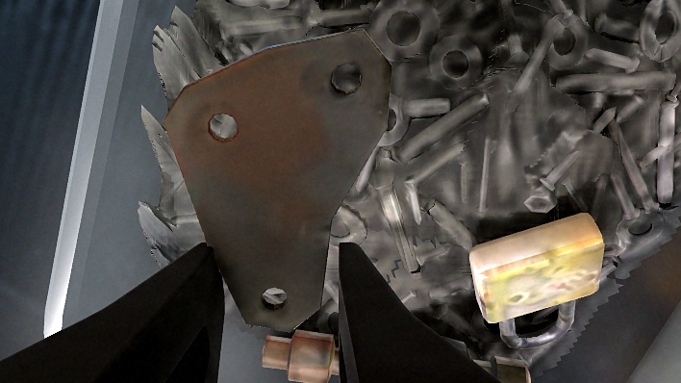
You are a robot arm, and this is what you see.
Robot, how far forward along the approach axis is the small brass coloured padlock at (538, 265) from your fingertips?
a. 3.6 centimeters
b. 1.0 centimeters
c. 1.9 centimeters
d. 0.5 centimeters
a
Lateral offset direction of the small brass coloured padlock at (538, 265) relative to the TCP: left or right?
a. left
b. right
b
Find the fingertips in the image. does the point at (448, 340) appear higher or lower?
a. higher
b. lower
b
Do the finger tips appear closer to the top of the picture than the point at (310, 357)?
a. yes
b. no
a
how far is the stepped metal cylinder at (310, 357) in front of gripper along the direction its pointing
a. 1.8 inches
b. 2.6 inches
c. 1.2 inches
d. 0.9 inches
a
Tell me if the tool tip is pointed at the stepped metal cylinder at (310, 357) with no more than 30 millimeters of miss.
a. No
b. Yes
a
